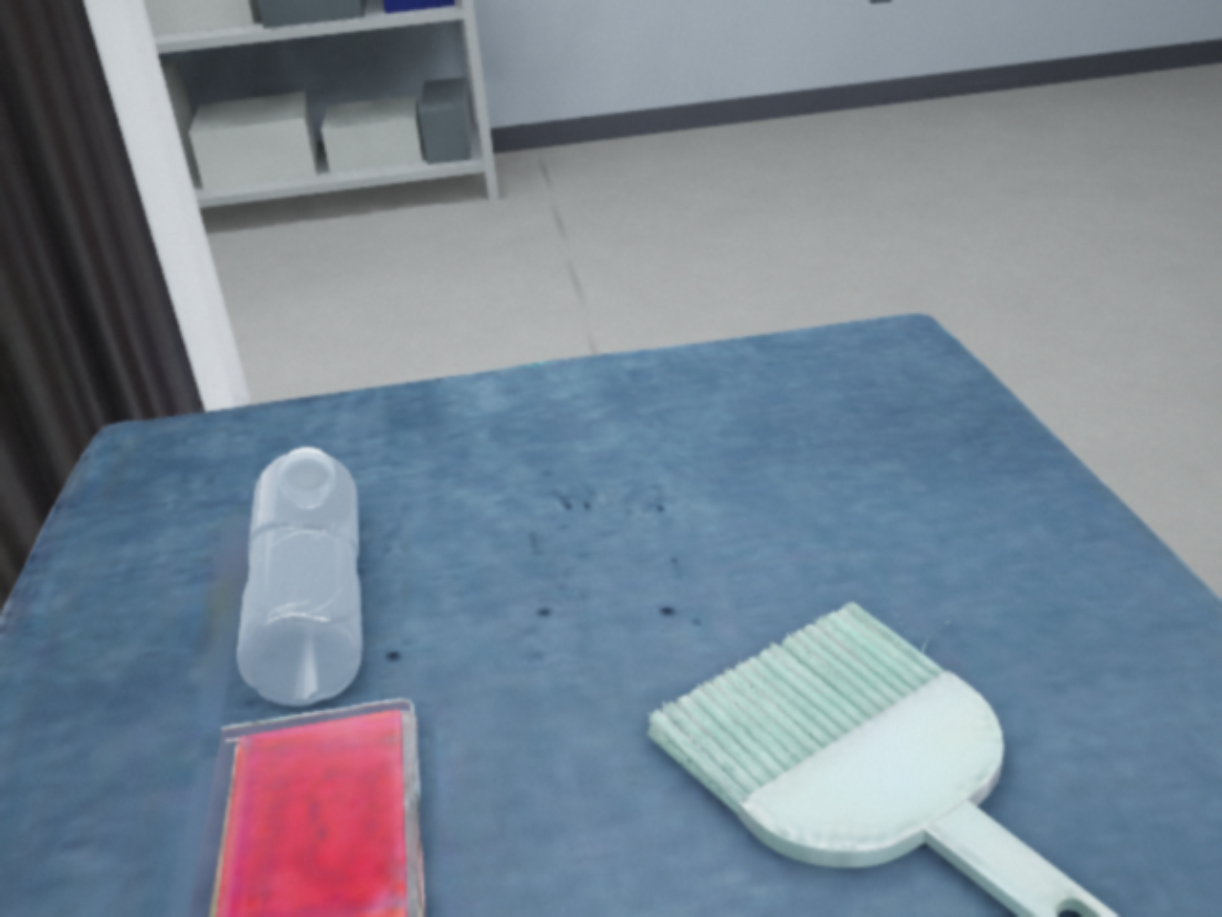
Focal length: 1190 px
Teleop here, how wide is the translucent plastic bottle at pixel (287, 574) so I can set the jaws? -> about 0.052 m
